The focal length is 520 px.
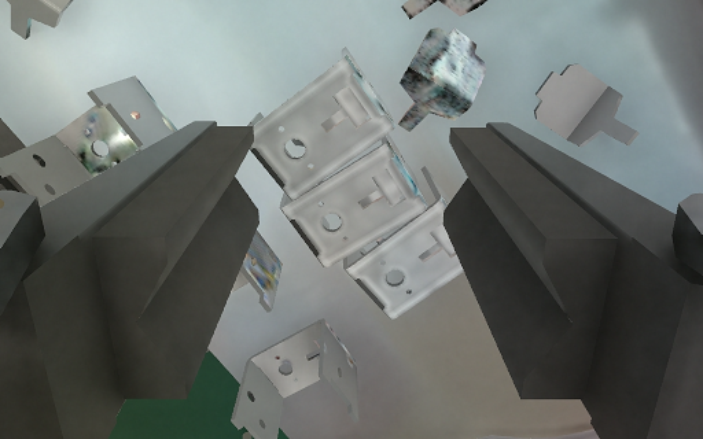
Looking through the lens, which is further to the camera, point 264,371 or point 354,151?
point 264,371

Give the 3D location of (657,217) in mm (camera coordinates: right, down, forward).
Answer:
(34, 0, 58)

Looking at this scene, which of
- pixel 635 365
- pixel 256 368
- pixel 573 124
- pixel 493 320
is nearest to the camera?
pixel 635 365

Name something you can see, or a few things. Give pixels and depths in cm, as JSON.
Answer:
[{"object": "small grey metal plate", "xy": [588, 117], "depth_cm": 16.0}]

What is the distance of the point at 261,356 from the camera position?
19.1 centimetres

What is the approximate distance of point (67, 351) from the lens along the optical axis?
0.05 meters

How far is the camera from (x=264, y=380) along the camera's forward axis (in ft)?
0.63

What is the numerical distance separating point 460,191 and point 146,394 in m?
0.07

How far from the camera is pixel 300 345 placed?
0.19 meters

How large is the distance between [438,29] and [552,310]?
0.355ft

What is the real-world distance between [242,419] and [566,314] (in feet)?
0.44

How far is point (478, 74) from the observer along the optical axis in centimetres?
15.2

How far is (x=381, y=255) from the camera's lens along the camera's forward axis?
0.474ft

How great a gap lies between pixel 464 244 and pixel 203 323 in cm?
4.8

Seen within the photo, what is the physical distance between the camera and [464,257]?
93mm

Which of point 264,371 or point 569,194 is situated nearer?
point 569,194

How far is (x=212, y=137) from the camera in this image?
0.315ft

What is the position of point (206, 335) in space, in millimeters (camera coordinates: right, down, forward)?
(-20, 16, 71)
